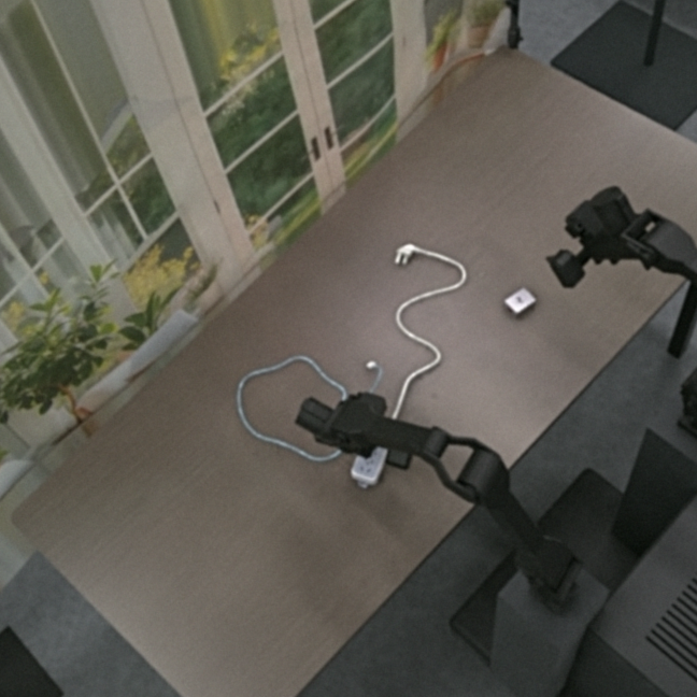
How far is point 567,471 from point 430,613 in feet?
1.72

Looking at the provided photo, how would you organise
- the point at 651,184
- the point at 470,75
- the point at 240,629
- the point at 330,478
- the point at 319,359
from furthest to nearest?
the point at 470,75, the point at 651,184, the point at 319,359, the point at 330,478, the point at 240,629

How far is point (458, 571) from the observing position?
8.747ft

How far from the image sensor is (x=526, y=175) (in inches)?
92.27

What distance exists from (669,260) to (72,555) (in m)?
1.22

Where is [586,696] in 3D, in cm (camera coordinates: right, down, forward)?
(51.1, 74.4, 226.9)

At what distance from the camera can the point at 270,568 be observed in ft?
6.38

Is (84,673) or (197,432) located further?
(84,673)

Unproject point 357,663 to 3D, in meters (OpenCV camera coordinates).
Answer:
(0.022, 0.765, 2.578)

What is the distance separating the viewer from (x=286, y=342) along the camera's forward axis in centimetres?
218.2

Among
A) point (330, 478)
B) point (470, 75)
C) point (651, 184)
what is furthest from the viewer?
point (470, 75)

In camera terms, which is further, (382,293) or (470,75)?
(470,75)

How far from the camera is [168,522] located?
2008 mm

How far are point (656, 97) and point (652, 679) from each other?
2102mm

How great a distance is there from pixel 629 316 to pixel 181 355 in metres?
0.94

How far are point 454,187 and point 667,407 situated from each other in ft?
2.26

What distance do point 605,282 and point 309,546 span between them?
831mm

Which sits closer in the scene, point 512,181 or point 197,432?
point 197,432

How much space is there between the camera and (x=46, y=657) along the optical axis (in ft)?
8.71

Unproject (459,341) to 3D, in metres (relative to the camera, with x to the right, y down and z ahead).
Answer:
(0.231, -0.015, 2.146)

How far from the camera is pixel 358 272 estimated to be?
2.25m

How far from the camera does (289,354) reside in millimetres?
2167

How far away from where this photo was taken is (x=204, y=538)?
1.99 metres
